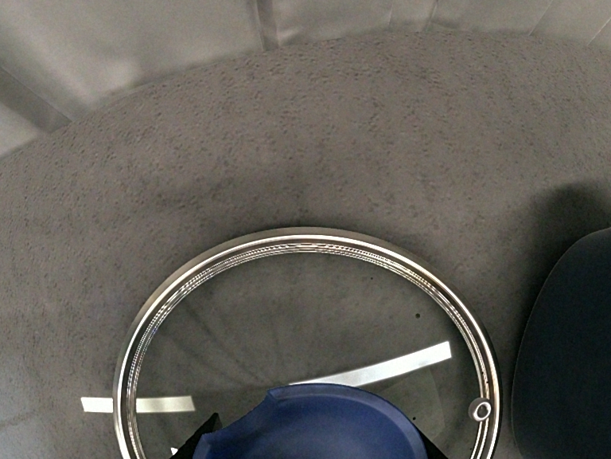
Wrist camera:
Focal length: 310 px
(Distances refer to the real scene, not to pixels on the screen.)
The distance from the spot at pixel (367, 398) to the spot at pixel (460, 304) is 3 inches.
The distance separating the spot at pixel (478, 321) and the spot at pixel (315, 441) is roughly 3 inches.
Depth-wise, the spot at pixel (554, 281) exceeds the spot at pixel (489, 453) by 1 inch.
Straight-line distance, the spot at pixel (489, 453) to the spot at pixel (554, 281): 3 inches.
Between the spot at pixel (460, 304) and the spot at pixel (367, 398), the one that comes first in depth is the spot at pixel (367, 398).
